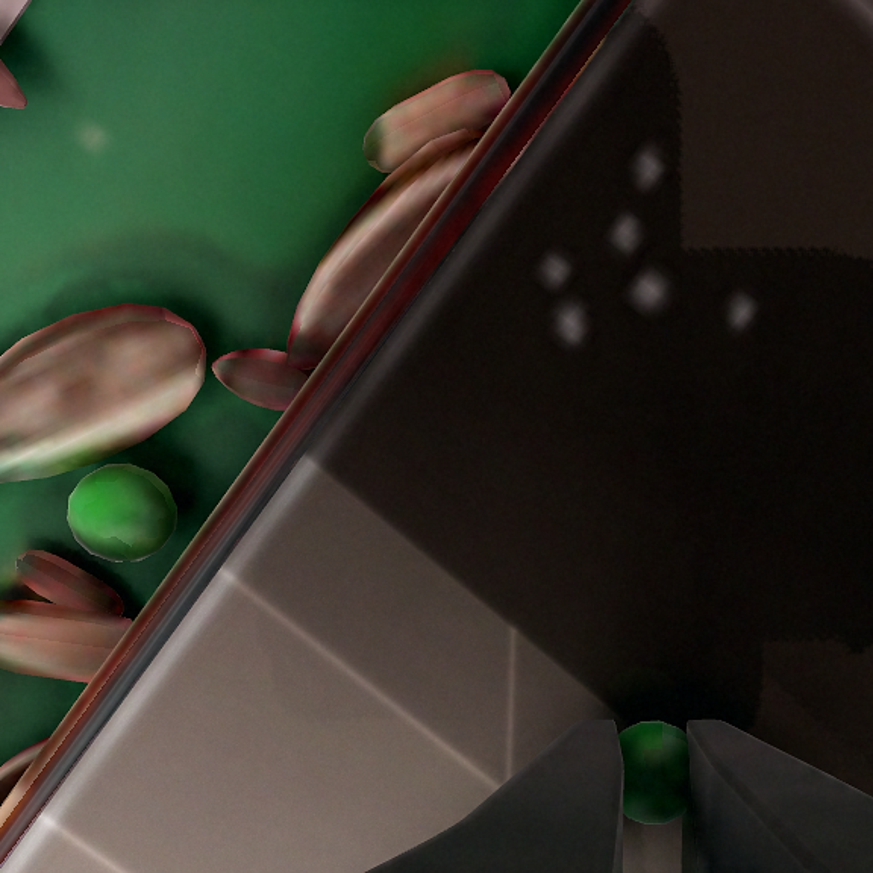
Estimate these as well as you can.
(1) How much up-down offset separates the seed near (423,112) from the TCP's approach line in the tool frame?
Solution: Up by 2.0 inches
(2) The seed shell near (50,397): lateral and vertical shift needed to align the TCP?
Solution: Left by 1.9 inches and up by 1.1 inches
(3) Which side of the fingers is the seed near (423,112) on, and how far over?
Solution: Left by 0.7 inches
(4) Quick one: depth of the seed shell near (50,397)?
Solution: 3.5 inches
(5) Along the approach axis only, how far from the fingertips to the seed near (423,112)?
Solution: 0.6 inches
